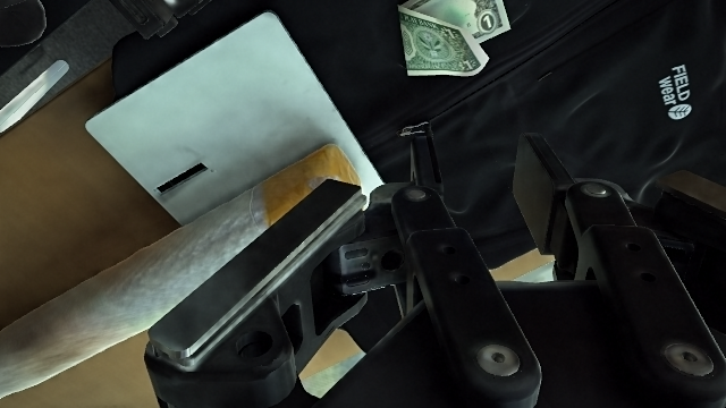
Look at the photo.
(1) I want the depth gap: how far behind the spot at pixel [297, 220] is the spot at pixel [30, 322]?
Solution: 44.5 cm
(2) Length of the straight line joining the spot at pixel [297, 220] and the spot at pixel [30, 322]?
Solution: 57.1 cm
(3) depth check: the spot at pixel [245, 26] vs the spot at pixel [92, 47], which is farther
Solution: The spot at pixel [92, 47]
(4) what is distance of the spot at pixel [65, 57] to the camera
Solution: 112.7 cm
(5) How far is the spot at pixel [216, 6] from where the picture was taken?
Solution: 41.5 cm
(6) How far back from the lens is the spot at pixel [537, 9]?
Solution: 44.5 cm
